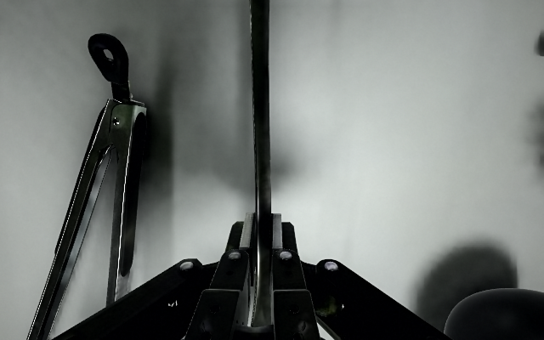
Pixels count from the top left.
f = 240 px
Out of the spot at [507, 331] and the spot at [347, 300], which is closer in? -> spot at [347, 300]
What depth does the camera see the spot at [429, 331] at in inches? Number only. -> 2.8
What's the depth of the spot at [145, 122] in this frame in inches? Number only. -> 6.8
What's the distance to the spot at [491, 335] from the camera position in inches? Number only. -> 5.8
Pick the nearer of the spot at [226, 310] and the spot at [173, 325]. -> spot at [226, 310]
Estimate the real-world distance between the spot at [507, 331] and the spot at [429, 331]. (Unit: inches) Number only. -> 5.0
